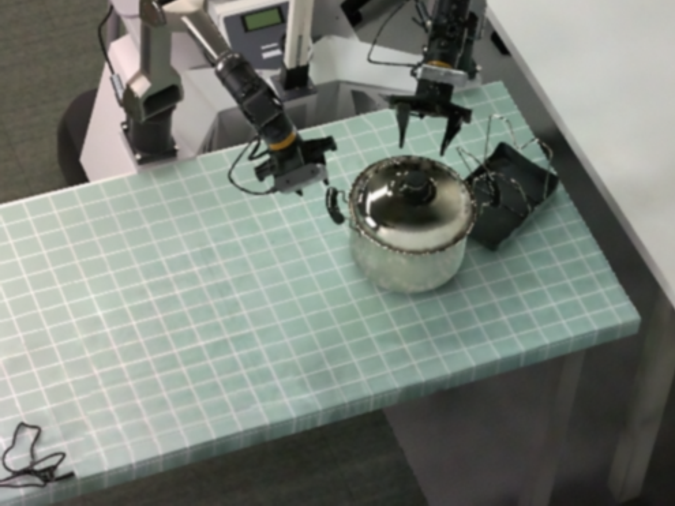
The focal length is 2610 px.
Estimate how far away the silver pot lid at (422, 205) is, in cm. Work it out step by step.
Real span ≈ 21.3 cm
Endpoints: (350, 205), (473, 205)
Span in pixels = 473 - 350 = 123 px
Depth = focal length * real span / span in pixels = 2610 * 21.3 / 123 = 452.0 cm
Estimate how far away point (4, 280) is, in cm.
450.7
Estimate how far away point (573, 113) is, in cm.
490.1
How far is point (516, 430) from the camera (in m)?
5.327
